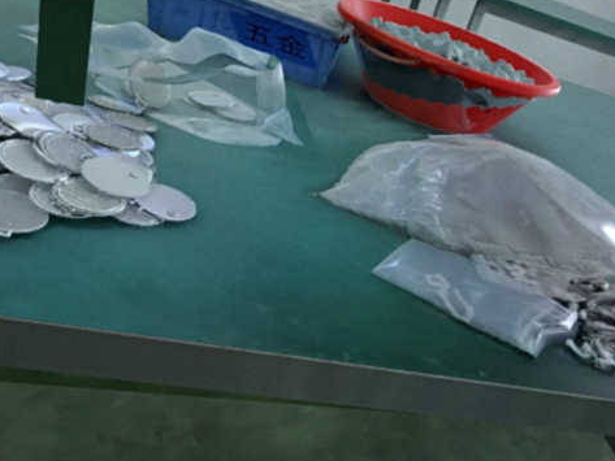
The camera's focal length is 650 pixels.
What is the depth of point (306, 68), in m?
0.746
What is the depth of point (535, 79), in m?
0.854
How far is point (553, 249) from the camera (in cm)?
53.6
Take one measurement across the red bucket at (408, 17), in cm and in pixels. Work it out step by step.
Physical span ≈ 27.2 cm
Edges: (338, 11), (557, 92)
Span in the image = sqrt((557 - 338)^2 + (92 - 11)^2) = 233 px
